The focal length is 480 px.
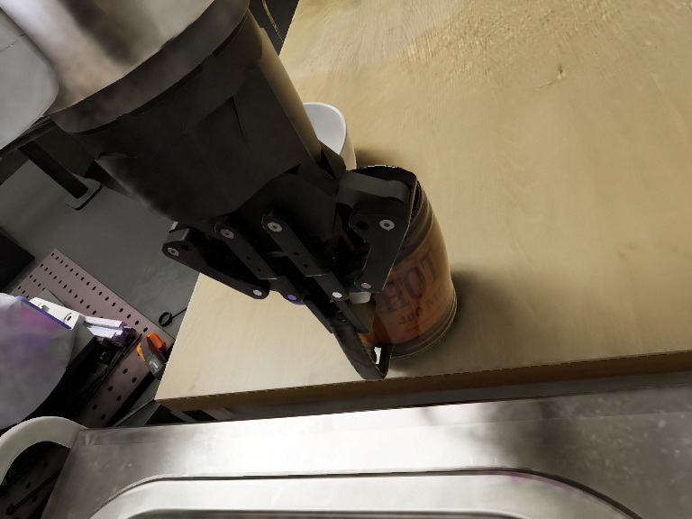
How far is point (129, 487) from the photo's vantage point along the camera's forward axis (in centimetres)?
38.8

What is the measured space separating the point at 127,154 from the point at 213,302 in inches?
13.42

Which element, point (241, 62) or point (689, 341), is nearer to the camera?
point (241, 62)

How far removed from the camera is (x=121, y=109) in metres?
0.136

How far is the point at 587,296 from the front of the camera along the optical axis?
0.316 metres

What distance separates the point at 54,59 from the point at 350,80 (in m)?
0.554

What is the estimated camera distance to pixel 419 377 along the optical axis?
33.7 cm

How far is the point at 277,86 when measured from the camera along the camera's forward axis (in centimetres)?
16.3

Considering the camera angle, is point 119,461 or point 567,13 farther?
point 567,13

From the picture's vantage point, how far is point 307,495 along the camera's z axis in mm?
318

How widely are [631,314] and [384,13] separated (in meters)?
0.589

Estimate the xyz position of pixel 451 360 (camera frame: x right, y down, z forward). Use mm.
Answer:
(73, 70, 329)

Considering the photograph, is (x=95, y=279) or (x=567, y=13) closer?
(x=567, y=13)

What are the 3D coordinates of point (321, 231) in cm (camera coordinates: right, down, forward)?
(-1.1, -1.2, 20.5)

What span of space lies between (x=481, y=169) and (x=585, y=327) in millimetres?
178

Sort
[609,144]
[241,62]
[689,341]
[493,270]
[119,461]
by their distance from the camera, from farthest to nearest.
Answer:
[119,461] > [609,144] > [493,270] > [689,341] > [241,62]

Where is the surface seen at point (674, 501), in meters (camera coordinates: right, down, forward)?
(0.163, 0.120, 0.239)

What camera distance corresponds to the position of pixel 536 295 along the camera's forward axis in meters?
0.332

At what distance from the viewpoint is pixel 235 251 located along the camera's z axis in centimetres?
21.9

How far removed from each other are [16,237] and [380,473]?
1033 mm

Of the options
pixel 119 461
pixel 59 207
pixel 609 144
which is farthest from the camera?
pixel 59 207

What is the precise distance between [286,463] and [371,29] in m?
0.605

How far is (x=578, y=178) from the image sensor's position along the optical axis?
1.237 ft
